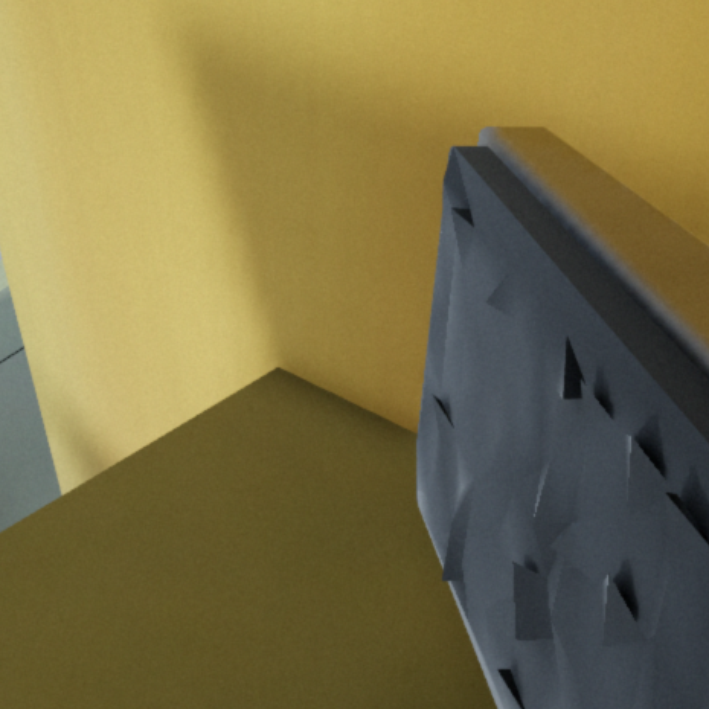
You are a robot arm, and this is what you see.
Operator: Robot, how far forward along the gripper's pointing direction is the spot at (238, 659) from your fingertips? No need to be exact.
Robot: Still 3 inches.
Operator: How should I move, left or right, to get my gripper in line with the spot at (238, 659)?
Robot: For the spot at (238, 659), it's right.
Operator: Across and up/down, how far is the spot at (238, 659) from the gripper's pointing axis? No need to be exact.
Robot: You'd move 1 inch to the right and 3 inches down.
